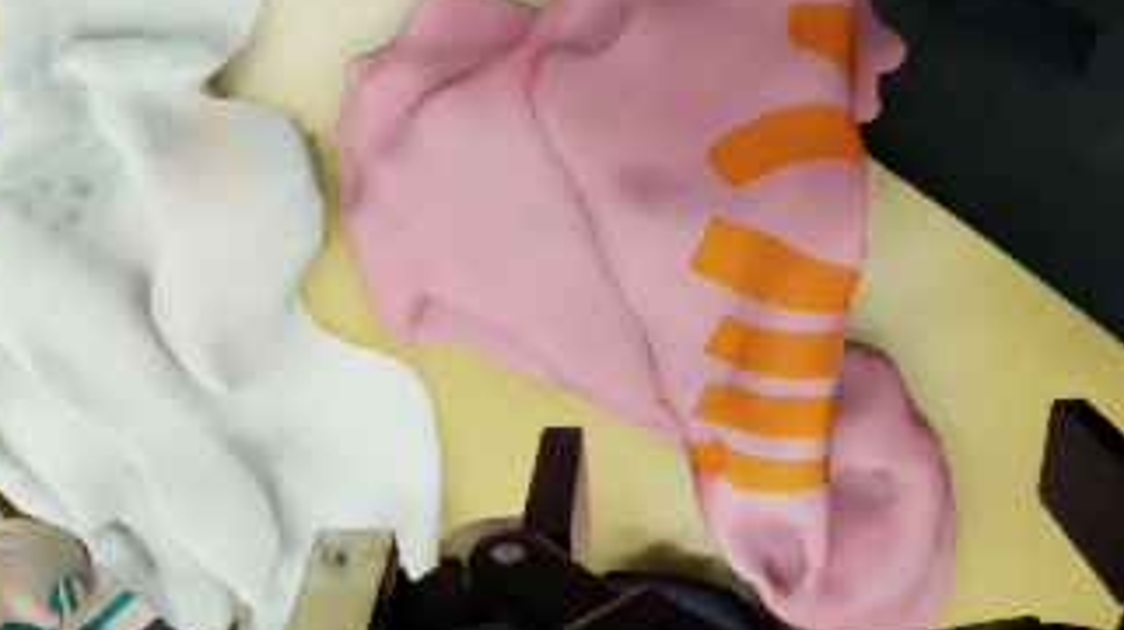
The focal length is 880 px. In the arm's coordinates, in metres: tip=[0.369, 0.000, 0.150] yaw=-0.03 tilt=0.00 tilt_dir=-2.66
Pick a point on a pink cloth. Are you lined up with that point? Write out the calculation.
Pink cloth: at (663, 159)
Where the gripper would land: (770, 324)
Error right in the picture ≈ -0.027 m
Error up in the picture ≈ 0.046 m
Picture right, in the arm's axes = (cos(yaw), sin(yaw)) = (cos(-0.03), sin(-0.03)) = (1.000, -0.030)
Picture up, in the arm's axes = (-sin(yaw), cos(yaw)) = (0.030, 1.000)
Move = error right * picture right + error up * picture up = -0.027 * (1.000, -0.030) + 0.046 * (0.030, 1.000) = (-0.026, 0.047) m
Goal = tip + move = (0.369, 0.000) + (-0.026, 0.047) = (0.343, 0.047) m
Distance to move = sqrt((-0.026)^2 + 0.047^2) = 0.054 m
Lined up (within 0.02 m)? 0.054 >= 0.02, so no
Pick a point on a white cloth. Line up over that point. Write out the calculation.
White cloth: at (211, 393)
Where the gripper would land: (770, 324)
Error right in the picture ≈ -0.179 m
Error up in the picture ≈ -0.029 m
Picture right, in the arm's axes = (cos(yaw), sin(yaw)) = (cos(-0.03), sin(-0.03)) = (1.000, -0.030)
Picture up, in the arm's axes = (-sin(yaw), cos(yaw)) = (0.030, 1.000)
Move = error right * picture right + error up * picture up = -0.179 * (1.000, -0.030) + (-0.029) * (0.030, 1.000) = (-0.180, -0.024) m
Goal = tip + move = (0.369, 0.000) + (-0.180, -0.024) = (0.189, -0.024) m
Distance to move = sqrt((-0.180)^2 + (-0.024)^2) = 0.182 m
Lined up to begin with (within 0.02 m)? 0.182 >= 0.02, so no
